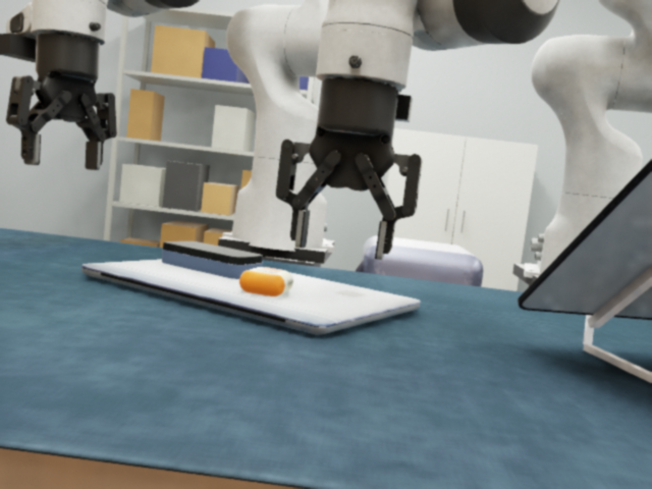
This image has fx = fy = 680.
the white stand near (647, 283) camera distance (cm):
56.3
the spot at pixel (327, 316) vs the black whiteboard eraser near (224, 258) nearer:
spot at pixel (327, 316)
d(the white stand near (647, 283), the black whiteboard eraser near (224, 258)) (cm):
40.7
the spot at pixel (278, 41)/the flat rectangular slab near (333, 306) closer to camera:
flat rectangular slab near (333, 306)
closer to camera (the spot at pixel (534, 305) vs the spot at pixel (640, 238)):
spot at pixel (640, 238)
the spot at pixel (346, 144) camera range (cm):
65.3
